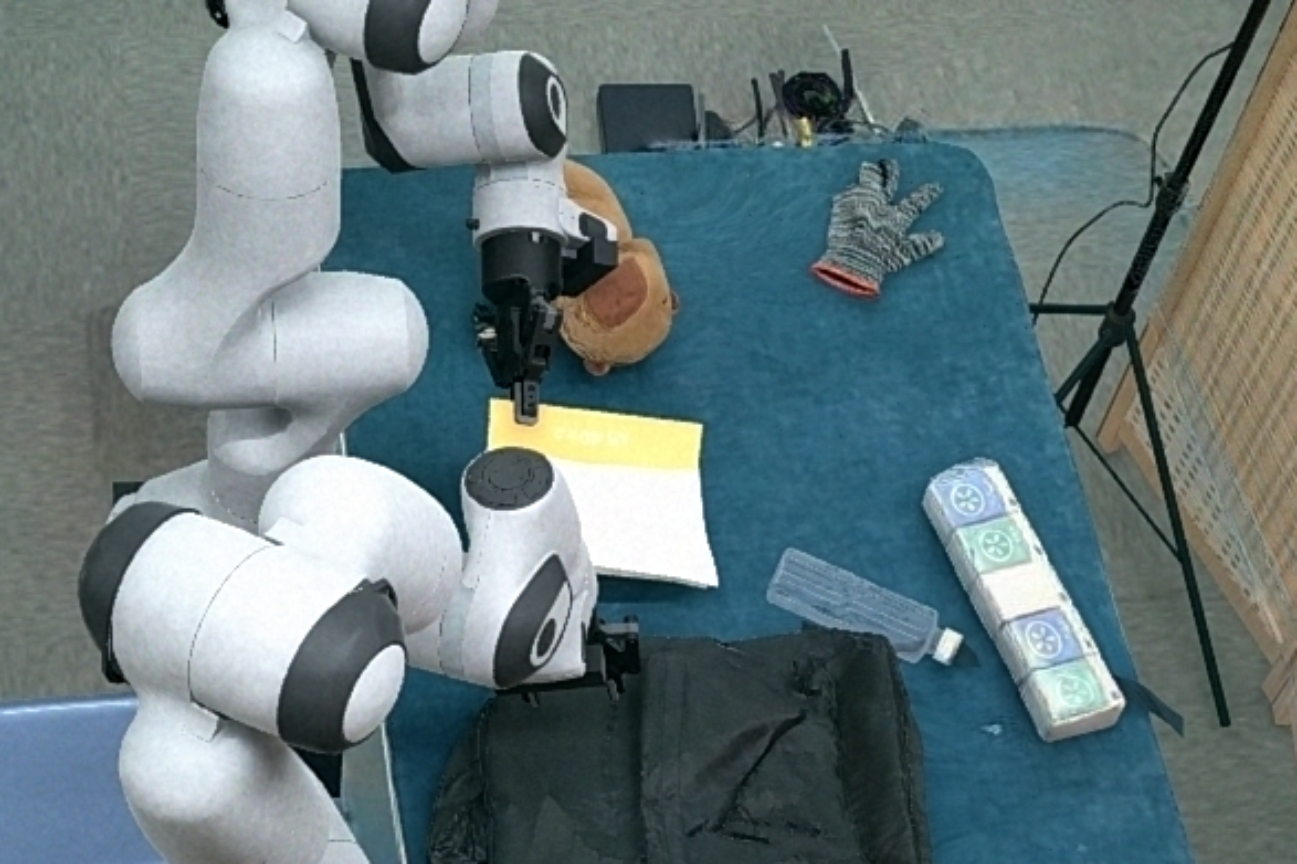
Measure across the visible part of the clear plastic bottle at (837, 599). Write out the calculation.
Physical size ≈ 16.7 cm
Endpoints: (774, 572), (938, 642)
Size in pixels = √((938 − 774)² + (642 − 572)²) = 178 px
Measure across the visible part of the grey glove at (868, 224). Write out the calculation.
Physical size ≈ 11.5 cm
Endpoints: (830, 205), (927, 253)
Size in pixels = √((927 − 830)² + (253 − 205)²) = 108 px
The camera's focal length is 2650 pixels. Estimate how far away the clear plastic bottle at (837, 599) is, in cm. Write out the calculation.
Distance from the camera = focal length × physical size / size in pixels = 2650 × 16.7 / 178 = 248.6 cm
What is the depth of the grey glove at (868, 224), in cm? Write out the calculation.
Distance from the camera = focal length × physical size / size in pixels = 2650 × 11.5 / 108 = 282.2 cm
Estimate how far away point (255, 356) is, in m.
2.138
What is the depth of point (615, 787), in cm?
235.8
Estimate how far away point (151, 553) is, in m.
1.646
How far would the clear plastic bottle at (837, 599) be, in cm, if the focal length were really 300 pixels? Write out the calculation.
Distance from the camera = focal length × physical size / size in pixels = 300 × 16.7 / 178 = 28.1 cm
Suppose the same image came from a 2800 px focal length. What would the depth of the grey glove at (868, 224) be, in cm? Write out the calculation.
Distance from the camera = focal length × physical size / size in pixels = 2800 × 11.5 / 108 = 298.1 cm
